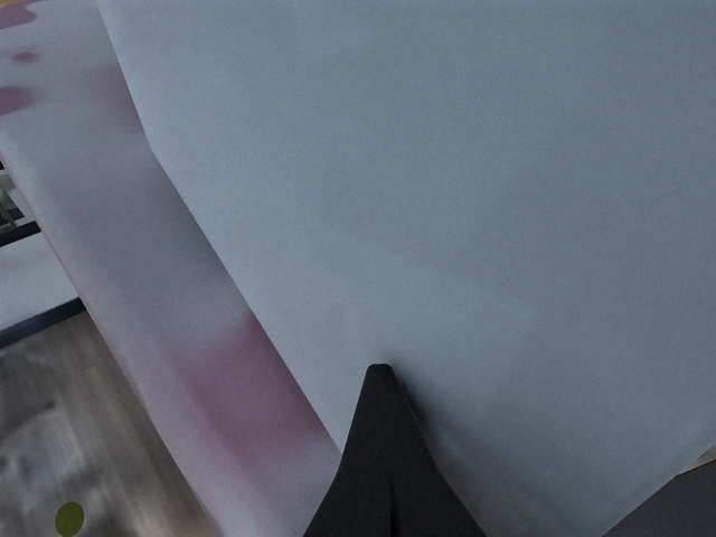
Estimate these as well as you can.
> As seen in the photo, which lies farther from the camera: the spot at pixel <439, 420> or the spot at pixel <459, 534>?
I'd go with the spot at pixel <439, 420>.
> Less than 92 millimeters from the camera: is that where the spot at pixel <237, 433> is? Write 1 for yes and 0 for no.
0
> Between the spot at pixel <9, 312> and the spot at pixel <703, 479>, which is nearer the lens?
Should be the spot at pixel <703, 479>.
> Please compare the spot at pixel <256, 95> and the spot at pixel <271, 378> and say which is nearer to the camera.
The spot at pixel <256, 95>, by the look of it.
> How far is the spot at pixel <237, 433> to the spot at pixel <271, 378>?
Around 30 millimeters.
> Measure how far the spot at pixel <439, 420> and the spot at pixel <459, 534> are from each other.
Close to 32 millimeters.
